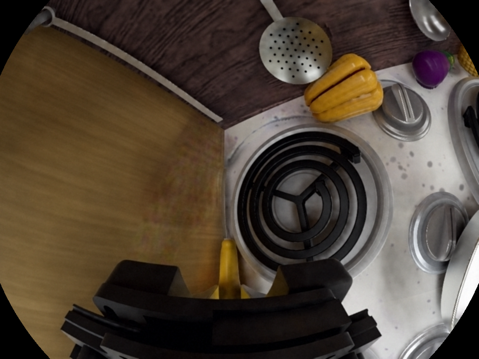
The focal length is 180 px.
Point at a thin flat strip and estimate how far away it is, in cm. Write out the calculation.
Position in the image: (222, 211)
Edge pixels: (223, 238), (224, 168)
Size in pixels = sqrt((224 - 223)^2 + (238 - 168)^2) = 70 px
Physical size ≈ 7.4 cm
Distance = focal length * physical size / size in pixels = 180 * 7.4 / 70 = 19.0 cm
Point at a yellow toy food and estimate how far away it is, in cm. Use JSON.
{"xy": [228, 271], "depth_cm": 13.8}
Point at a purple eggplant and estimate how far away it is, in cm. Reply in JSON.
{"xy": [419, 83], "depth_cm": 8.5}
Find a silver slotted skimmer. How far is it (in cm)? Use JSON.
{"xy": [304, 47], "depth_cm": 10.3}
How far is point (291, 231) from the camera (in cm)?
12.8
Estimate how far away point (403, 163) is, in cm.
9.2
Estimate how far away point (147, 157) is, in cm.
12.4
